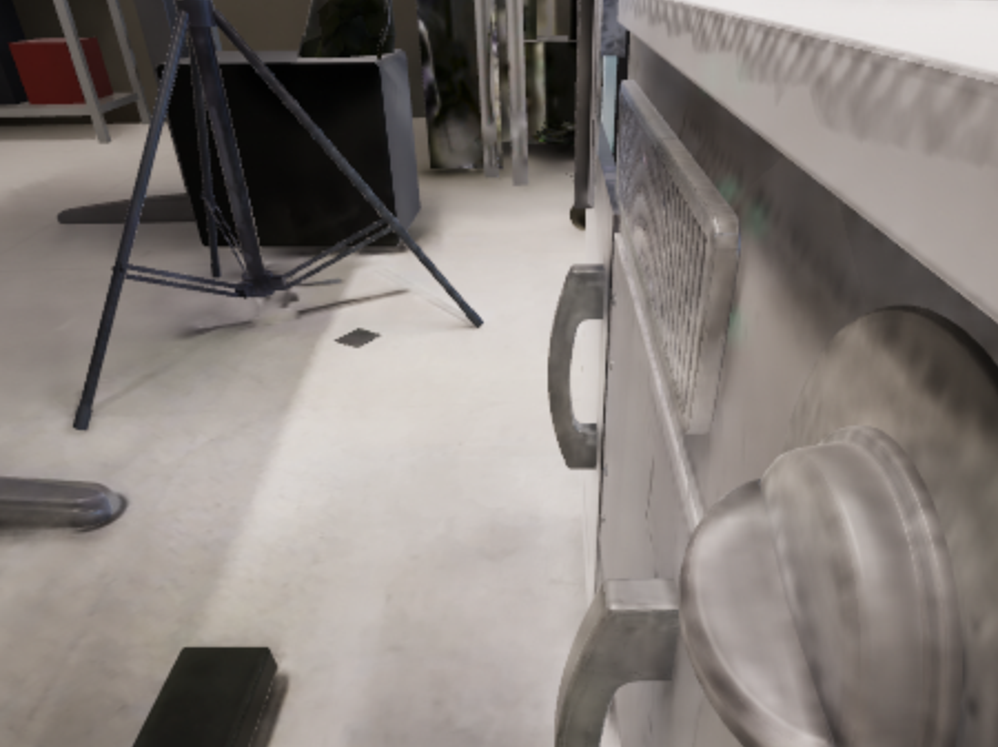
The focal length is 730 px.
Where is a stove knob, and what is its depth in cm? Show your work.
Location: (801, 581)
Edge pixels: (701, 685), (957, 600)
Size in pixels = sqrt((957 - 701)**2 + (685 - 600)**2) = 270 px
Actual size ~ 2.3 cm
Distance = focal length * actual size / size in pixels = 730 * 2.3 / 270 = 6.2 cm
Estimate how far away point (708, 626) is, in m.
0.069
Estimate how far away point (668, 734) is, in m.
0.194
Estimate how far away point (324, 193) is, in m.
1.389
